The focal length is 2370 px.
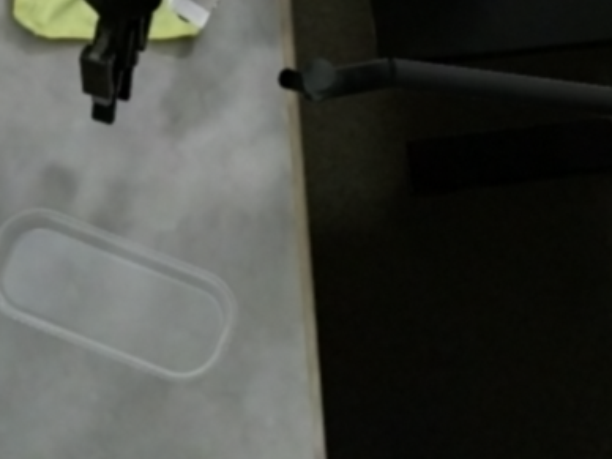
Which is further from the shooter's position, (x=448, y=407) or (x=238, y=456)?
(x=448, y=407)

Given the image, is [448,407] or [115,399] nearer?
[115,399]

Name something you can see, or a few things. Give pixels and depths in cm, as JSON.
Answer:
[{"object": "clear tray", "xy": [125, 276], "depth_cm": 237.4}]

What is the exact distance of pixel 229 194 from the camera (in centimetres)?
239.9

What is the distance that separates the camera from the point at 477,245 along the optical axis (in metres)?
3.175

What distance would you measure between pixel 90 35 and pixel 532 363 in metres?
0.965

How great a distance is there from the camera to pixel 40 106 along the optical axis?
2.411 meters

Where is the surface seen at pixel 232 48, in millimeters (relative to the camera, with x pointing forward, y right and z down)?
(2434, -75, -185)

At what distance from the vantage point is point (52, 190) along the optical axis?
239.2 cm

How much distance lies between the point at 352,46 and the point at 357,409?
49.7 cm

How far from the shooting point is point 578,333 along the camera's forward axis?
3155 millimetres

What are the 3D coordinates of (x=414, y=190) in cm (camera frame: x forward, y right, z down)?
(307.5, 14.0, -5.1)

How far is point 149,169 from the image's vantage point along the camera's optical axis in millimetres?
2402

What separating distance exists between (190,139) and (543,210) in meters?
0.896

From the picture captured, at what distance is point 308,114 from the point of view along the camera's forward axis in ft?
10.515

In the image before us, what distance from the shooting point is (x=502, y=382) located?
3.136 m

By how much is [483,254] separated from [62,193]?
920mm
